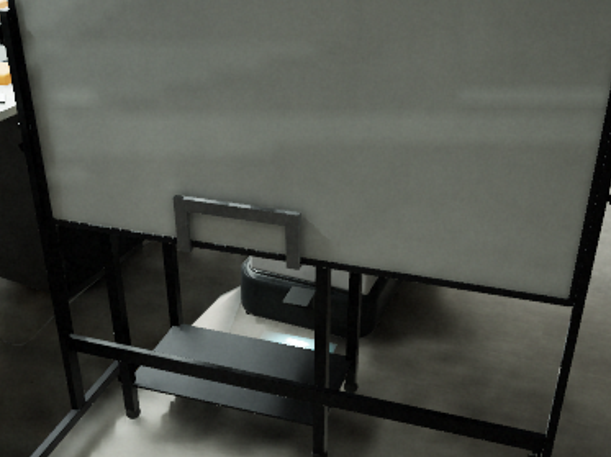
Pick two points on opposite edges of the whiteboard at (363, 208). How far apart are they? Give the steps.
Physical span ≈ 126.5 cm
Edges: (34, 208), (605, 208)
Span in pixels = 605 - 34 = 571 px
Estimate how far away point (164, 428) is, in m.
2.381
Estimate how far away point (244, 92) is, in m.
1.668
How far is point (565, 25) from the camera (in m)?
1.417
